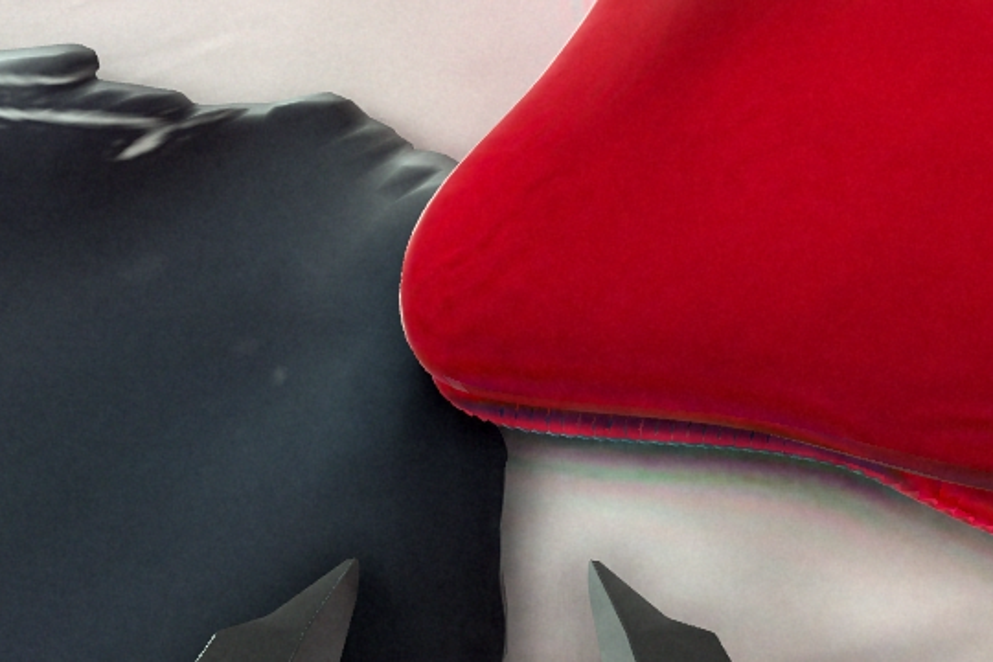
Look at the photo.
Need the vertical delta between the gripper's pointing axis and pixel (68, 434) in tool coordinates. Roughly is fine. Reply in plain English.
Go 2 centimeters up.
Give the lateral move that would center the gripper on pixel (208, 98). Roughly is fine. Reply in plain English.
10 centimeters left, more or less.
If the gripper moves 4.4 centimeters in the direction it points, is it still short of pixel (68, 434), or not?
no
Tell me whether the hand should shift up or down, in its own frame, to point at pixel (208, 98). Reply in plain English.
To aim directly at pixel (208, 98), the end effector must shift, in its own frame, up.
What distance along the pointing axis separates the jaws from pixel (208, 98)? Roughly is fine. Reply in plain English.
Pixel (208, 98): 11 centimeters.
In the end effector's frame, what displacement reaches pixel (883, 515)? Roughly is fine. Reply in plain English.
Looks like 9 centimeters right, 0 centimeters up and 2 centimeters forward.
